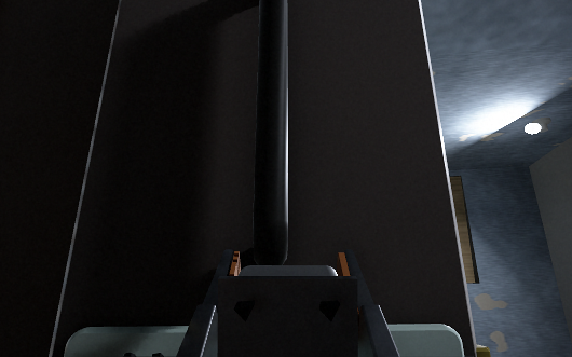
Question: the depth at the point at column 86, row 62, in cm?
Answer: 31.7 cm

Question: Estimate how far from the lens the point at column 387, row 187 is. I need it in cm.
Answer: 20.3 cm

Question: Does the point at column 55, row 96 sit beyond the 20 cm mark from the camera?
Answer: Yes

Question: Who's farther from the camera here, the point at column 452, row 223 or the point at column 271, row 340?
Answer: The point at column 452, row 223

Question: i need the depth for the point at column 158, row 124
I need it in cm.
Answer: 21.0 cm

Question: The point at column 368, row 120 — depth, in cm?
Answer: 21.6 cm

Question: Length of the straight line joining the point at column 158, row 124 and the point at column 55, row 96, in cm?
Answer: 16.7 cm

